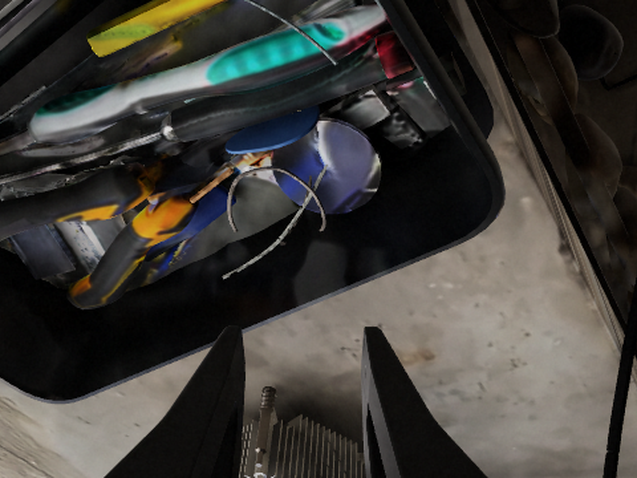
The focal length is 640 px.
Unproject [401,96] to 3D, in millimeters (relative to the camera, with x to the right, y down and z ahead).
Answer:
(24, -42, 187)

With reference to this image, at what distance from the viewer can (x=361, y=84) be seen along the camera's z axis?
0.18 metres

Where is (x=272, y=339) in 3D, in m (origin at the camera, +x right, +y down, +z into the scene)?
(-0.021, 0.045, 0.289)

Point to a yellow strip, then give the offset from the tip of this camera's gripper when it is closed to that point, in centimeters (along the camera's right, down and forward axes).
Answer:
(134, 28), offset (-4.8, -8.1, 4.4)

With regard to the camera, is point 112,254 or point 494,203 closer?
point 494,203

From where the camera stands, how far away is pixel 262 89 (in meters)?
0.18

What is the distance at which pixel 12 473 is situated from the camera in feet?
1.29

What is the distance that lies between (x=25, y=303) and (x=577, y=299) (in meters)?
0.22

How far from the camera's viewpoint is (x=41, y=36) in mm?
189

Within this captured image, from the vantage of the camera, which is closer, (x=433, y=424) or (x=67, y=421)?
(x=433, y=424)

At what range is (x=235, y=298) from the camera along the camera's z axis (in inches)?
8.63

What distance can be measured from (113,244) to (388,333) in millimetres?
124

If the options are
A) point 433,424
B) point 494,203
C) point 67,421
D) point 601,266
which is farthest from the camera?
point 601,266

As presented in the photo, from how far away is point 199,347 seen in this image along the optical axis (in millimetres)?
216

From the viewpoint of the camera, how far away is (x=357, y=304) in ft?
0.89

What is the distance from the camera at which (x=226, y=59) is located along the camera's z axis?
173mm

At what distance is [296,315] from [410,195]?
10.0 centimetres

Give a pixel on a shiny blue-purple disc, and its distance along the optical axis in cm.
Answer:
(337, 187), 20.4 cm

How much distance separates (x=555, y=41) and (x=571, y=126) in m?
0.05
